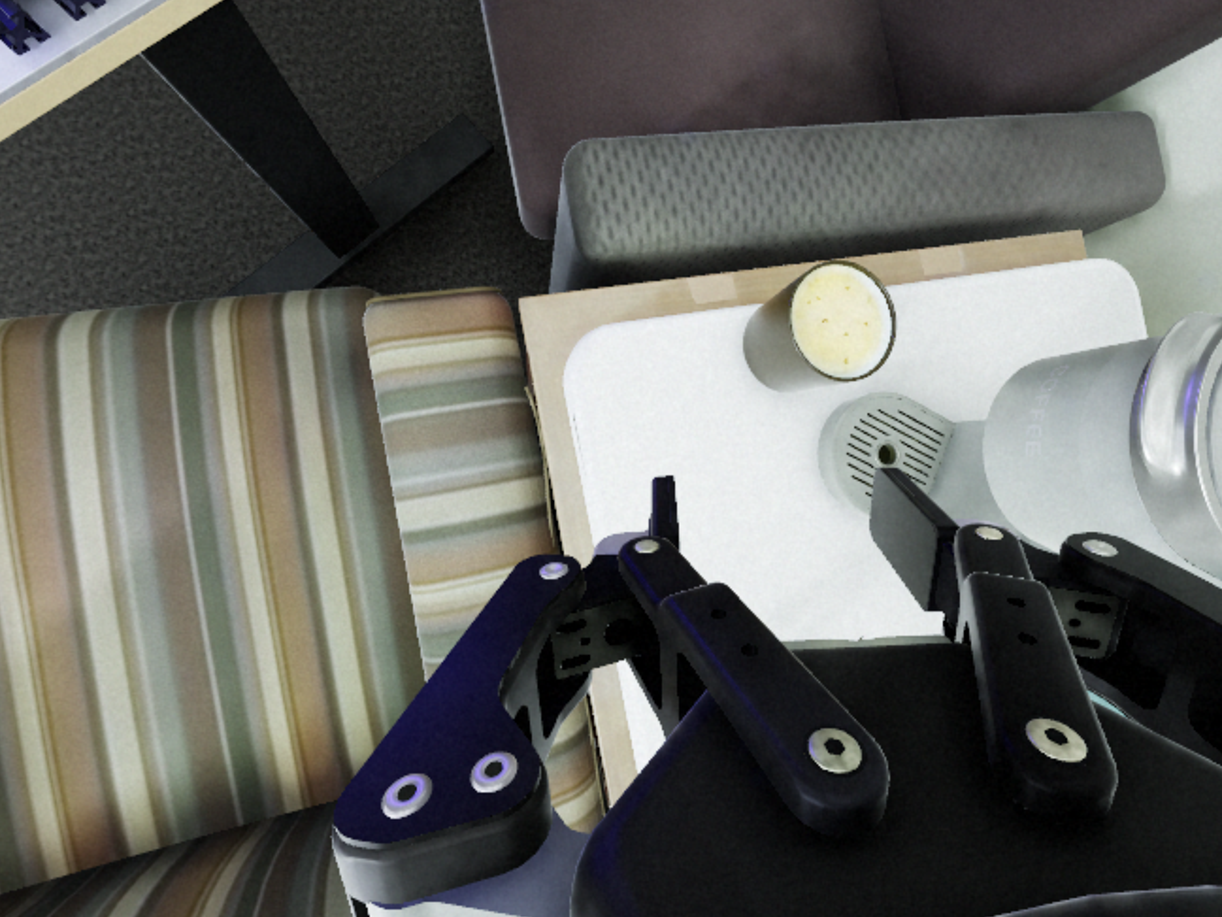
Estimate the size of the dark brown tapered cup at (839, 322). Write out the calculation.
Physical size ≈ 12.0 cm
Edges: (760, 382), (886, 287)
Size in the image = √((886 − 760)² + (382 − 287)²) = 158 px
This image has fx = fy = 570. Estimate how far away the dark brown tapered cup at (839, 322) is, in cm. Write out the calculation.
Distance = focal length × physical size ÷ size in the image = 570 × 12.0 ÷ 158 = 43.3 cm
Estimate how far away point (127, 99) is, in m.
0.970
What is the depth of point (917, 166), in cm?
62.2
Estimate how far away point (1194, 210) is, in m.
0.717
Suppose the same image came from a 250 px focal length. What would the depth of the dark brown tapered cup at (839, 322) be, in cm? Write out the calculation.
Distance = focal length × physical size ÷ size in the image = 250 × 12.0 ÷ 158 = 19.0 cm
